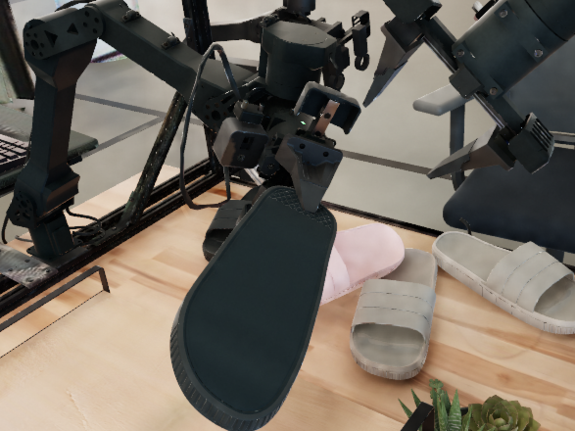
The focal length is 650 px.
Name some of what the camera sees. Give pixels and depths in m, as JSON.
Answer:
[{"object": "grey slide", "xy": [402, 340], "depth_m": 0.800}, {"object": "black slide", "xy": [264, 315], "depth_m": 0.459}]

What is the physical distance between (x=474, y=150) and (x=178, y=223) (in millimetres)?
724

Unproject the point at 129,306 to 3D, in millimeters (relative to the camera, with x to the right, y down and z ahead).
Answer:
(-169, 97, 702)

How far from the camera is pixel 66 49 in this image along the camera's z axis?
774 millimetres

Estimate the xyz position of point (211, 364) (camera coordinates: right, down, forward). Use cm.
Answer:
(-4.9, 9.7, 42.1)

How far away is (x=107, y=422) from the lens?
55.8 centimetres

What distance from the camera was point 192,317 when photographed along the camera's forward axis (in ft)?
1.44

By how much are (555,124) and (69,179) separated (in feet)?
4.83

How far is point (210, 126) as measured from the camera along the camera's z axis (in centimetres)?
73.4

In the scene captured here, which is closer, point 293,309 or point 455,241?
point 293,309

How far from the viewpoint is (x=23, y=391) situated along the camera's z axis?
602 mm

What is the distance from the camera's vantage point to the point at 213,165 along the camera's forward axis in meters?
1.26

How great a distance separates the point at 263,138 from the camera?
0.63m

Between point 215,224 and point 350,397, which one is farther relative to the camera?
point 215,224

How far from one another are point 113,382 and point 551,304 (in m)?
0.55

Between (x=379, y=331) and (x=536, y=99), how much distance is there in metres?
1.33

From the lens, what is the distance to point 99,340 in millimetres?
656

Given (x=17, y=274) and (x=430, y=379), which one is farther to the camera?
(x=17, y=274)
